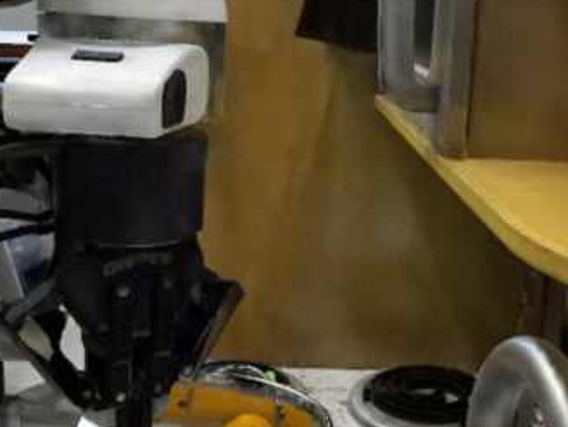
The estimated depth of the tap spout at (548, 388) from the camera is 32.5 centimeters.
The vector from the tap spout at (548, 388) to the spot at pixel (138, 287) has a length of 20.7 centimeters.
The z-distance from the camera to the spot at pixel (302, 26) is 74.4 centimeters.
